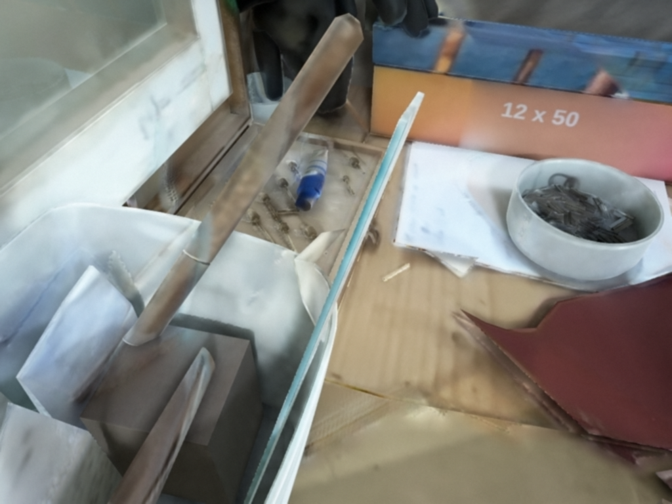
Comparing how far the brown stick near <188, 397> and the ruler near <331, 303> are from the camera, the farther is the brown stick.
Of the blue capped tube near <312, 180> and the dark red sandpaper sheet near <592, 352>, the one nearer the lens is the dark red sandpaper sheet.
The image puts point <39, 295> at a depth of 209 millimeters.
